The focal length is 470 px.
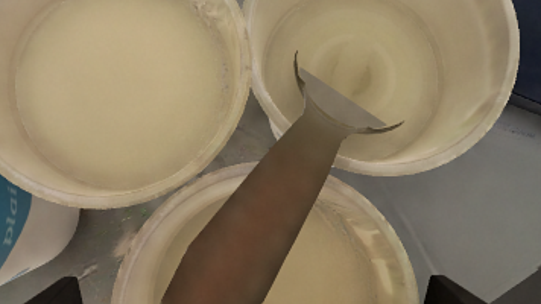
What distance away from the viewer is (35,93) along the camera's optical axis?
130 millimetres

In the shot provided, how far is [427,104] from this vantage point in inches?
5.96

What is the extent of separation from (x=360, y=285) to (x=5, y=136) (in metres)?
0.101

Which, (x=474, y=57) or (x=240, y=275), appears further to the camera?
(x=474, y=57)

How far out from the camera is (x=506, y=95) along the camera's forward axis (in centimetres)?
11.6

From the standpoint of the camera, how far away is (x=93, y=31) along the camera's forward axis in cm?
13.3

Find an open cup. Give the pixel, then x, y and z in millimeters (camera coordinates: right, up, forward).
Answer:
(55, 61), at (-61, 26, 131)

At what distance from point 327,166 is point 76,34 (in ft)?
0.287

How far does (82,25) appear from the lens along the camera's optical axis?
0.133m

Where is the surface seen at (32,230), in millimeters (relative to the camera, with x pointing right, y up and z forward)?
(-73, -24, 141)

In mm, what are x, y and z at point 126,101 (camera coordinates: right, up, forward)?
(-41, 14, 131)

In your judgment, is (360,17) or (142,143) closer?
(142,143)

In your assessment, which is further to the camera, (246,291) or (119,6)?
(119,6)

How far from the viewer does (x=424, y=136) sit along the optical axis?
0.144 metres

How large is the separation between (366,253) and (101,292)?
11.9cm

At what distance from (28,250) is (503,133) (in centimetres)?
19.4

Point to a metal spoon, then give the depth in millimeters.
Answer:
[240,254], 61 millimeters

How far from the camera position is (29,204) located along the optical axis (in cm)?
13.7

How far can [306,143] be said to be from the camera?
0.096 m
